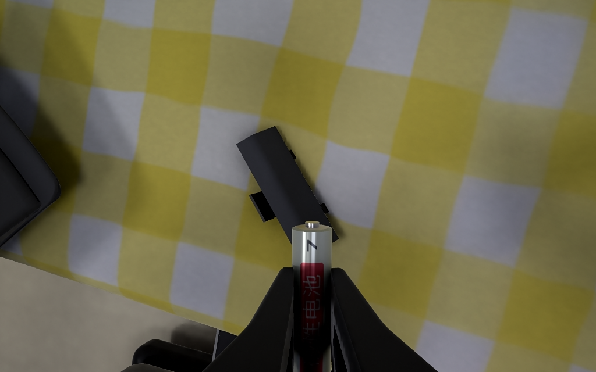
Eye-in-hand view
* **the black battery cover at x=281, y=183 distance to camera:** 20.0 centimetres.
* **point x=268, y=200 camera range:** 20.0 centimetres.
* **camera range to point x=296, y=311:** 12.5 centimetres.
* **dist point x=291, y=347 to the black battery cover at x=281, y=183:** 9.1 centimetres.
